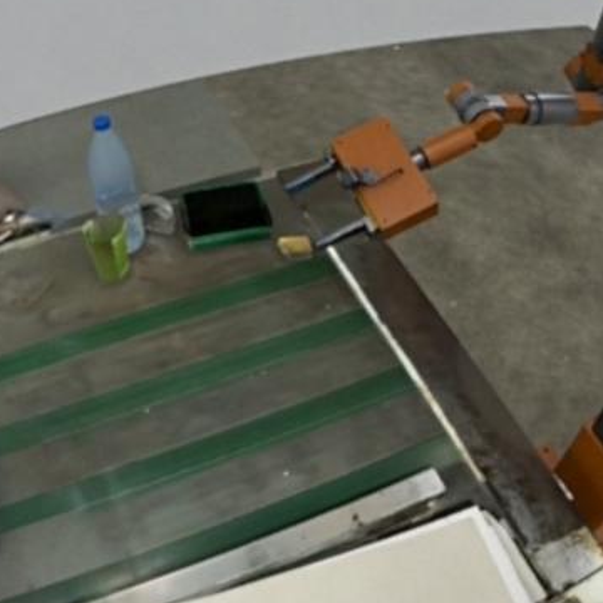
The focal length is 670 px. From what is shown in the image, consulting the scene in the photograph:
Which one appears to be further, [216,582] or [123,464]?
[123,464]

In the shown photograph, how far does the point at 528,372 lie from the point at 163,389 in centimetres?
151.1

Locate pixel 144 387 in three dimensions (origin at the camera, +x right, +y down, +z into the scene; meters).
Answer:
(-0.250, 0.136, 1.037)

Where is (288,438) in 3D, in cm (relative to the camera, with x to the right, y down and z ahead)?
(-2.0, 20.4, 98.4)

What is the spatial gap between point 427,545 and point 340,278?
531mm

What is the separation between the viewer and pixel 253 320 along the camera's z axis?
1.137 m

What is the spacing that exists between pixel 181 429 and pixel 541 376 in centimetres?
154.4

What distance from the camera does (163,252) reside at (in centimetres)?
124.6

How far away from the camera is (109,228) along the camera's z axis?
1.166 metres

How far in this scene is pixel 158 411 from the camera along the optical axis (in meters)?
1.010

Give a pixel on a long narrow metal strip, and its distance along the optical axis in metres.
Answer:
(421, 484), 0.902 metres

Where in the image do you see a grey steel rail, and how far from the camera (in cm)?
(488, 431), 98.8 cm

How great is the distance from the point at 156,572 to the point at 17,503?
23.9 centimetres

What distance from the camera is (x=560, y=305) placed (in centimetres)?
238.4

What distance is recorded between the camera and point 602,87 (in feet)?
3.362

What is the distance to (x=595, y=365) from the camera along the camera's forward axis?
2.194m

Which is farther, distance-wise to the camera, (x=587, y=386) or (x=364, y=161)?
(x=587, y=386)

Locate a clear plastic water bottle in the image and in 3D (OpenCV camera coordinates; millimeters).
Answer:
[121, 186], at (-312, -199, 1117)

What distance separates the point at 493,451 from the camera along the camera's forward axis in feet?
3.165

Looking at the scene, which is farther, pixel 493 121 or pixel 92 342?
pixel 92 342
